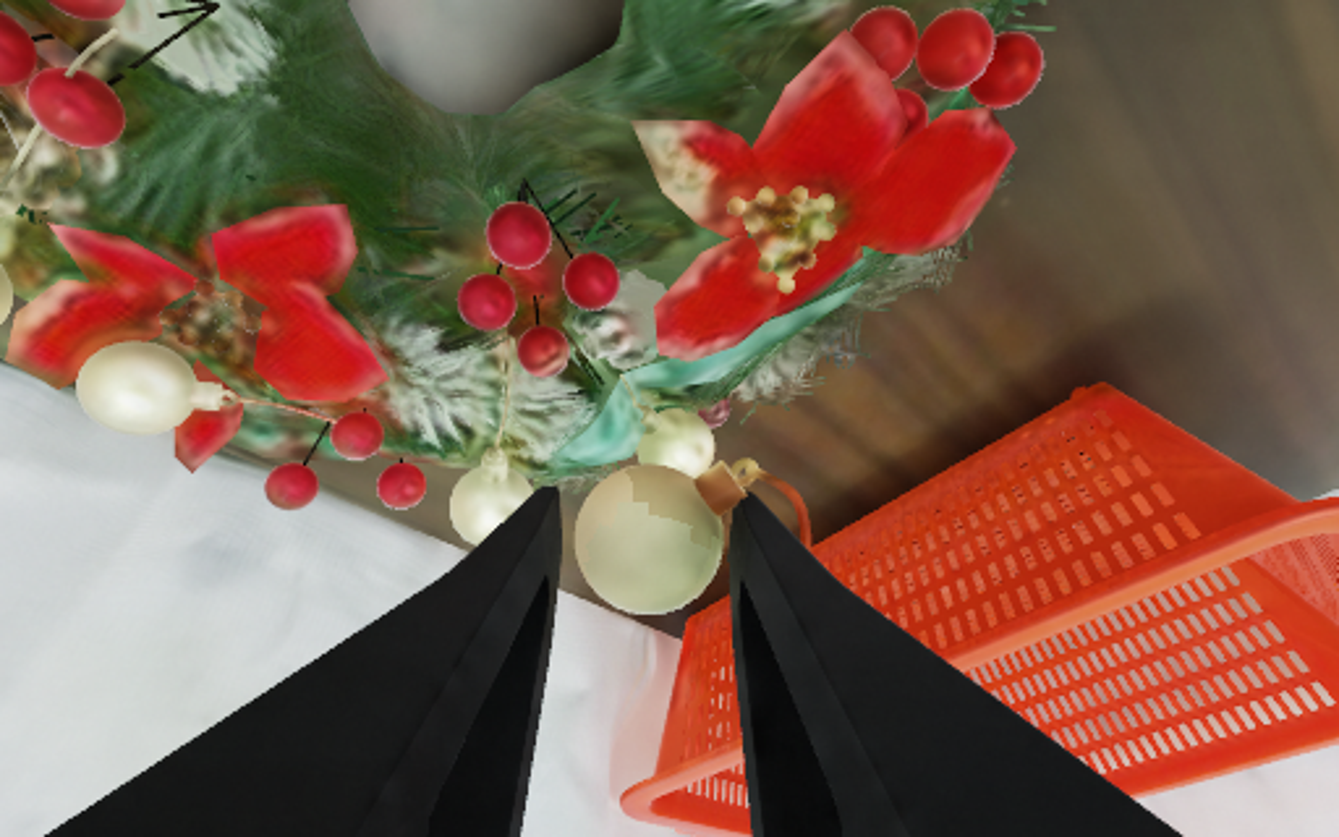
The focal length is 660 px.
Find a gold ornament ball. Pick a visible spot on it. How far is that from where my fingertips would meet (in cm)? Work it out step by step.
Where the fingertips would meet: pixel (646, 516), depth ≈ 11.3 cm
Gold ornament ball: pixel (642, 524), depth ≈ 9.7 cm
Ahead = object depth - fingertip depth = 9.7 - 11.3 = -1.6 cm
Right of the fingertips ≈ 0.0 cm
Down from the fingertips ≈ -0.1 cm
Distance = √(ahead² + right² + down²) = √((-1.6)² + 0.0² + (-0.1)²) = 1.6 cm
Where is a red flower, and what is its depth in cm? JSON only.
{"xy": [299, 260], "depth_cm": 15.7}
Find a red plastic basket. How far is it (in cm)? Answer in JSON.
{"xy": [1170, 519], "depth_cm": 22.4}
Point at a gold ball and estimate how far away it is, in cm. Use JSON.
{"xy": [479, 511], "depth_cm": 17.9}
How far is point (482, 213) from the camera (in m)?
0.177
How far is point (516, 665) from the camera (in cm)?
9.5
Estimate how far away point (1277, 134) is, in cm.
22.8
